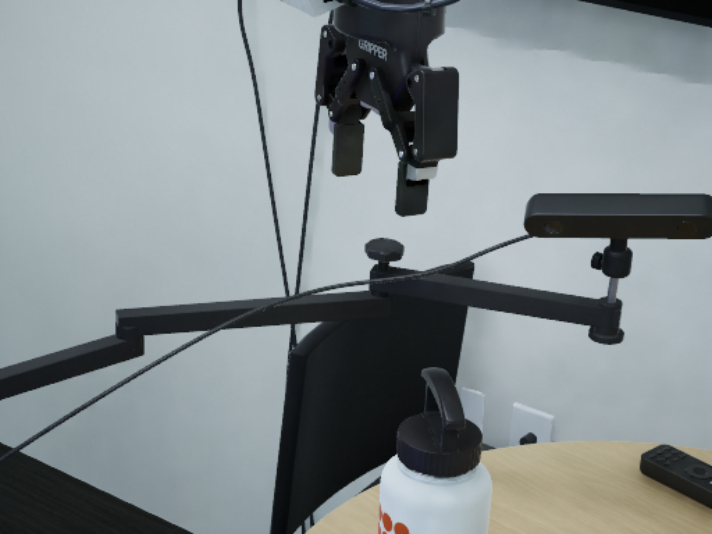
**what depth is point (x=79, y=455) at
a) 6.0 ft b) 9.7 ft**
b

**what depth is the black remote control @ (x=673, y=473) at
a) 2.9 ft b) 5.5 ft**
b

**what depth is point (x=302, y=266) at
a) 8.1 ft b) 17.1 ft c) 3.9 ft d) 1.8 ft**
a

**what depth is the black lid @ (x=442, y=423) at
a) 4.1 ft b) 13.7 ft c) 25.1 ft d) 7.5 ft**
a

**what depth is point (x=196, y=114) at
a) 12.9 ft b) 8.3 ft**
b

